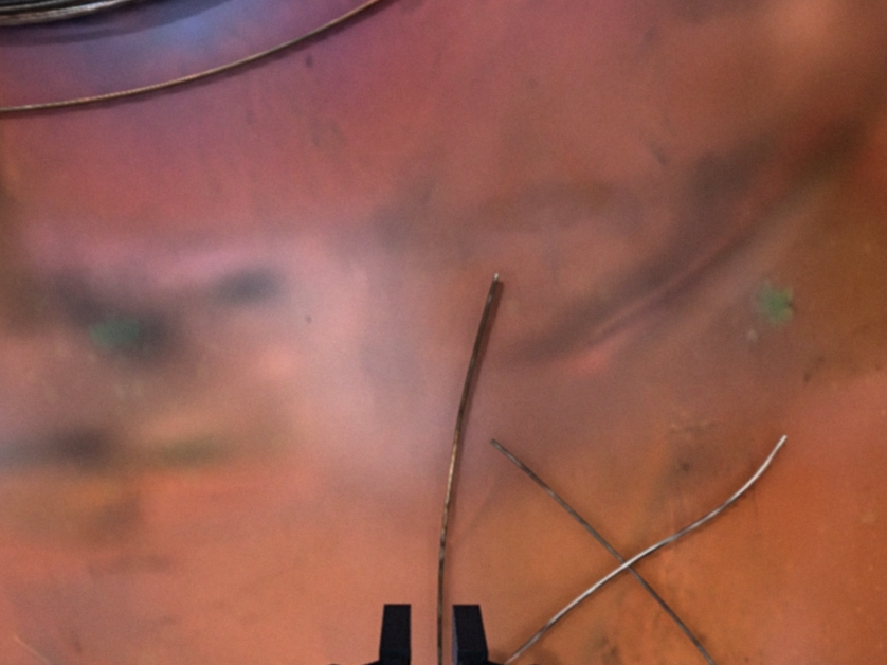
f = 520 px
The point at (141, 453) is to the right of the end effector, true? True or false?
false
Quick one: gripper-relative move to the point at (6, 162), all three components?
left by 15.4 centimeters, then up by 14.4 centimeters, then forward by 5.7 centimeters
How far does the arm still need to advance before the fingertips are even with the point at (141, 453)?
about 5.6 centimeters
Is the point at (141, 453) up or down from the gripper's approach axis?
up
